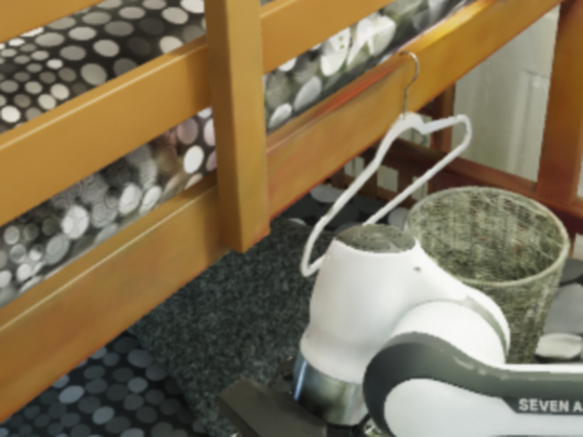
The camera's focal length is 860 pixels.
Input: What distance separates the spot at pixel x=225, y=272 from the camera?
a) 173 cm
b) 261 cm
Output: a
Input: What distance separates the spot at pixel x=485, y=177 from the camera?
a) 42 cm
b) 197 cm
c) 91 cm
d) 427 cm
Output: b
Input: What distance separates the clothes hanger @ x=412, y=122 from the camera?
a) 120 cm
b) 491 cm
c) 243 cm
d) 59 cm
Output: a
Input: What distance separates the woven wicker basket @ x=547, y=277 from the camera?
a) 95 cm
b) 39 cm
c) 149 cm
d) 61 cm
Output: c
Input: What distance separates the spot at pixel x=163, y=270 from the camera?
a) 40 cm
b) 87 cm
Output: b
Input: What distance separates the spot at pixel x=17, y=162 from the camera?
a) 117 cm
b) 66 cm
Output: b
